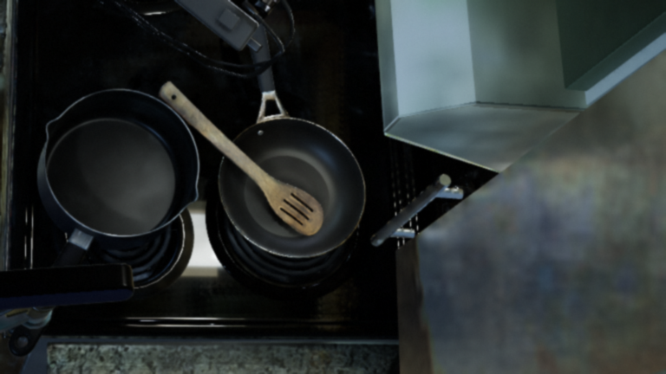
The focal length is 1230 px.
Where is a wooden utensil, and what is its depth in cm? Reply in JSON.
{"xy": [275, 194], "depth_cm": 174.1}
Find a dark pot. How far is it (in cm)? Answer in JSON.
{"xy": [109, 168], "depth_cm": 170.3}
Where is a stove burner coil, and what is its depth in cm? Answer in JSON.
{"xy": [296, 274], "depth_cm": 174.5}
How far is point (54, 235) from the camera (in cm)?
167.0
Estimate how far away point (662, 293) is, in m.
0.747
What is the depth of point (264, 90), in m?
1.758
